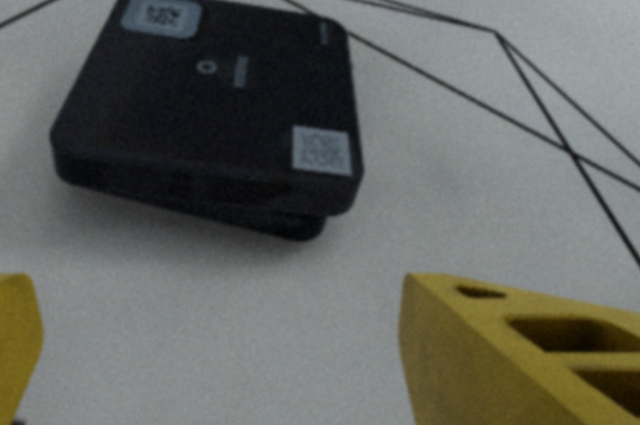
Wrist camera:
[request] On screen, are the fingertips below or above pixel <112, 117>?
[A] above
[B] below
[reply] [B] below
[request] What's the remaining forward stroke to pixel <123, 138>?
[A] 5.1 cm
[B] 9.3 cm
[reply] [B] 9.3 cm
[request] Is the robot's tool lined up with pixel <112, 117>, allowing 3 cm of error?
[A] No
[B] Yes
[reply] [A] No
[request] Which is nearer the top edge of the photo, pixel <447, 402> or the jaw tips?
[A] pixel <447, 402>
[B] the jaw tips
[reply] [B] the jaw tips
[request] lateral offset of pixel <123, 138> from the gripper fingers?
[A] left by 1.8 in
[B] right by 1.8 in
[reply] [A] left by 1.8 in
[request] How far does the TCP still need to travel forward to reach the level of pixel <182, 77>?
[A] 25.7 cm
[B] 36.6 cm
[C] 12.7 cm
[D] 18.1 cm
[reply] [C] 12.7 cm
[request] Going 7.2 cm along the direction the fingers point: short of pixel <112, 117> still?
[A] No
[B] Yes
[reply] [B] Yes
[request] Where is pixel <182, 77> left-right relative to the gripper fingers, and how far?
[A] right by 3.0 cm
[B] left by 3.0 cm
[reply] [B] left by 3.0 cm
